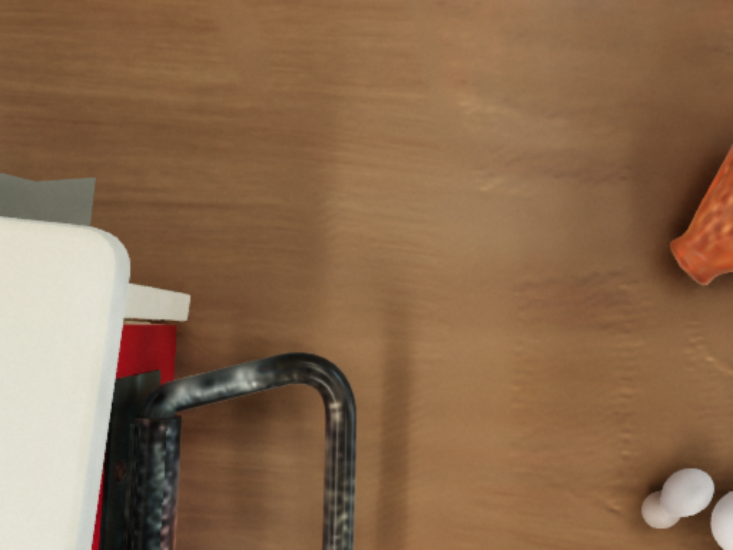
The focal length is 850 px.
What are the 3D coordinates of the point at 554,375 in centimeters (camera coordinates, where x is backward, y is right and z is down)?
(-27.8, 6.1, 3.3)

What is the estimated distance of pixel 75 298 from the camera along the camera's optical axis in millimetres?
182

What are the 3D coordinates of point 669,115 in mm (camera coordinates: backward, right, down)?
(-283, 100, -53)

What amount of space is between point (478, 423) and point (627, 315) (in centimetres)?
6.0

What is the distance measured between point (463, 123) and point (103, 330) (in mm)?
149

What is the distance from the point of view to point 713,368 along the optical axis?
27.7cm

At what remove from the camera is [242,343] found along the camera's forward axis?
282mm

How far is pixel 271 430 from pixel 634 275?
129mm

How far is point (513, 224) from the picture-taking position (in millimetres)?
282

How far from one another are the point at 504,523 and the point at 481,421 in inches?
1.31

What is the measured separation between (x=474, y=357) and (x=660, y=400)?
0.202ft

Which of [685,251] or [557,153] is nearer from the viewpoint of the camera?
[685,251]

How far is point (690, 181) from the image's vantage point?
28.1 centimetres

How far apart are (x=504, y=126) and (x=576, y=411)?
0.316 ft

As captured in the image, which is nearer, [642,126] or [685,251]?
[685,251]

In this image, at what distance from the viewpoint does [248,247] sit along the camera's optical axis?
284 millimetres

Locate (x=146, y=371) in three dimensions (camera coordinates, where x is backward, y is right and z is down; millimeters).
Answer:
(-248, -64, 28)

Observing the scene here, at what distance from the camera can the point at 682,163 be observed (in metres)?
0.282

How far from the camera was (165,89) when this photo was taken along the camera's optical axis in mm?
289

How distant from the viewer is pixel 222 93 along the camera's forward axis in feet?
0.945
